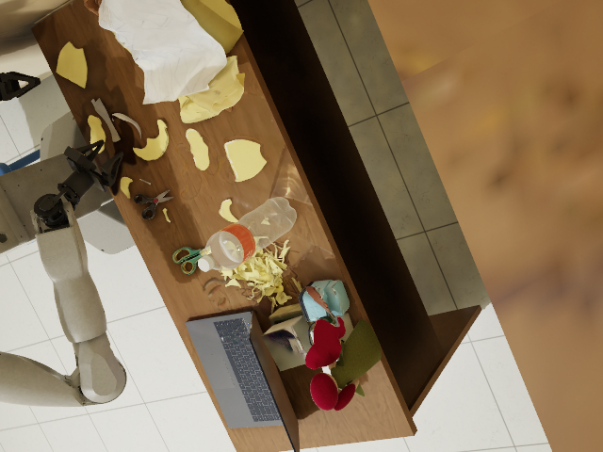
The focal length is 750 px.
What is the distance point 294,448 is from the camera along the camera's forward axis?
1.78 meters

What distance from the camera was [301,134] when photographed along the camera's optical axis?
1.85m

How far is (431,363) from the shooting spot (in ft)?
6.80

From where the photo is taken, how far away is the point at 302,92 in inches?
75.01

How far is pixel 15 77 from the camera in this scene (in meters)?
1.92

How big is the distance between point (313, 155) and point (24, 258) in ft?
6.65

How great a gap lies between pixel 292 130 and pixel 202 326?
0.60 m

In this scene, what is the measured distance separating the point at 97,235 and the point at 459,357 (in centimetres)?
127.4

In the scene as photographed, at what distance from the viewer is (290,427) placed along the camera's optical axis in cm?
184.3

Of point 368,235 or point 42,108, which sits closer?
point 368,235

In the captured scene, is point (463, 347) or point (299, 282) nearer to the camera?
point (299, 282)

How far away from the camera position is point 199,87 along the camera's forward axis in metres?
1.71

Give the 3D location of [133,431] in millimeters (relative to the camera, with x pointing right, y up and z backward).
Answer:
(-770, -943, -3479)

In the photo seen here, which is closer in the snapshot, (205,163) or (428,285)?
(205,163)

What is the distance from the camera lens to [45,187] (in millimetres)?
2062

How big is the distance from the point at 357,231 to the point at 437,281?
601mm

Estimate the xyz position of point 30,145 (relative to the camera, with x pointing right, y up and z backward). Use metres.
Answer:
(-1.115, 0.332, -3.140)
